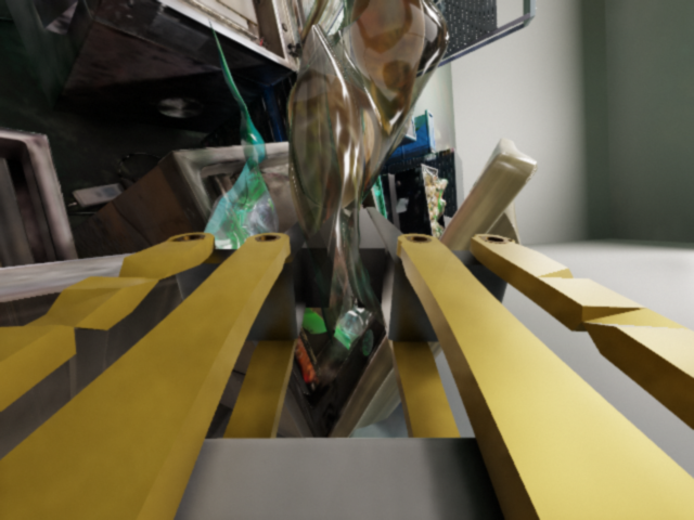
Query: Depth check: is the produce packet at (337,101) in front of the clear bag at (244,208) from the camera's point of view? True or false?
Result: true
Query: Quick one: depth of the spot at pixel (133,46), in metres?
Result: Depth: 0.533 metres.
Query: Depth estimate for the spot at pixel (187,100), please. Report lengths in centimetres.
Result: It's about 77.7 centimetres away.
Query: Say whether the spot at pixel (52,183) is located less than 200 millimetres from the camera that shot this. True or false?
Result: false
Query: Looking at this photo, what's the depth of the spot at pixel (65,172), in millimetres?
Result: Around 757 millimetres.
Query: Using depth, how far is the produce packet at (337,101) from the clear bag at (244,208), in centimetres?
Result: About 28.8 centimetres, straight-line.
